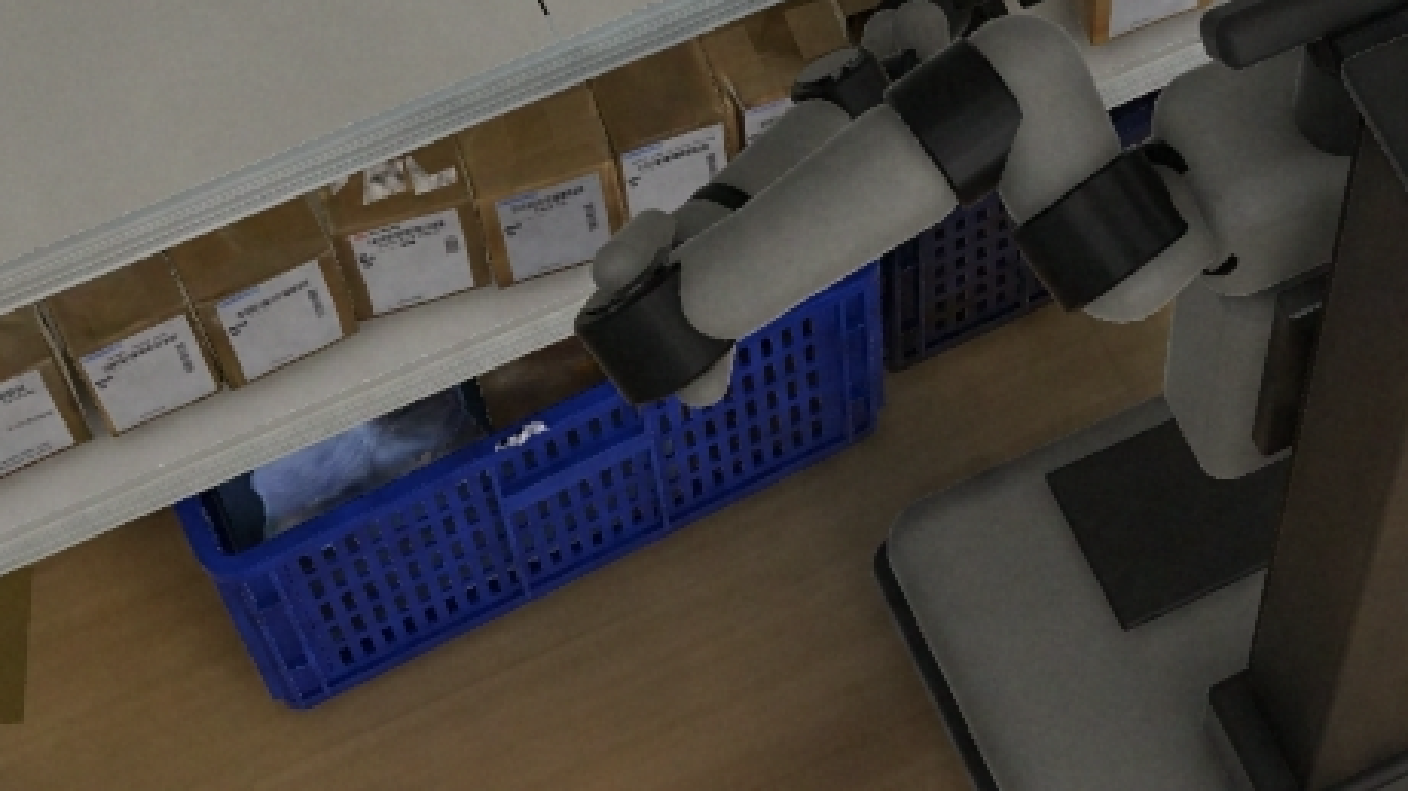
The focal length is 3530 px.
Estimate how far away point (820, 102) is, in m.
2.33
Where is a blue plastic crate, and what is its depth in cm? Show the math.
Pixel: (838, 374)
Edge pixels: (226, 609), (882, 383)
Apparent span = sqrt((882 - 226)**2 + (609 - 383)**2) = 694 px
Real span ~ 58.3 cm
Depth = focal length * real span / apparent span = 3530 * 58.3 / 694 = 296.5 cm
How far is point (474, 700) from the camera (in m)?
2.99
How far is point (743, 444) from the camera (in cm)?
301.2
